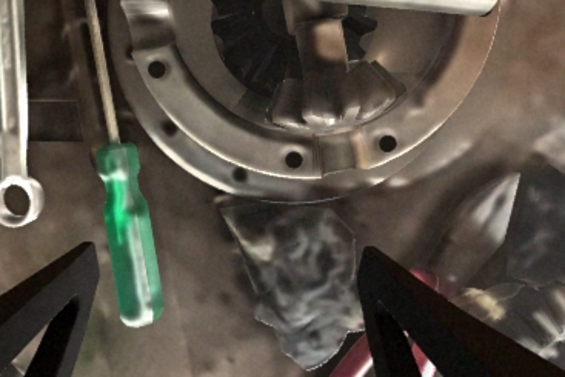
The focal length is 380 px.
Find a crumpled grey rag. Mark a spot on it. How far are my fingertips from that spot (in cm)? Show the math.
Where the fingertips would meet: at (227, 261), depth ≈ 11.3 cm
Crumpled grey rag: at (284, 263), depth ≈ 22.5 cm
Ahead = object depth − fingertip depth = 22.5 − 11.3 = 11.2 cm
Right of the fingertips ≈ 3.2 cm
Down from the fingertips ≈ 3.7 cm
Distance = √(ahead² + right² + down²) = √(11.2² + 3.2² + 3.7²) = 12.2 cm
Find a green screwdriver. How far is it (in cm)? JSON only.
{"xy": [134, 263], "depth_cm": 21.9}
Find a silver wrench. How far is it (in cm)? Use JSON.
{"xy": [11, 110], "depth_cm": 23.1}
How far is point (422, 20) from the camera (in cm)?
18.9
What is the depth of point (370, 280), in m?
0.10
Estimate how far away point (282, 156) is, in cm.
17.1
